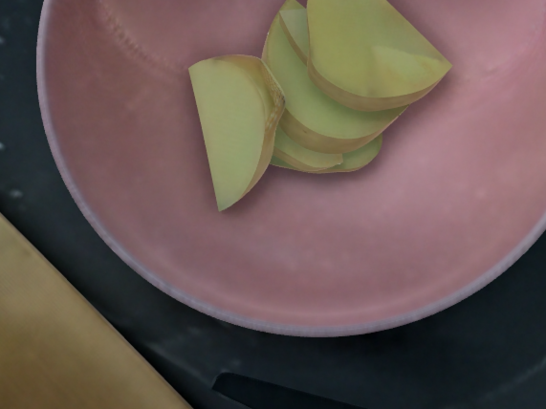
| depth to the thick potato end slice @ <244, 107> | 0.298 m |
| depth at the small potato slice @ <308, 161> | 0.306 m |
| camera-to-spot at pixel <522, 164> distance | 0.282 m |
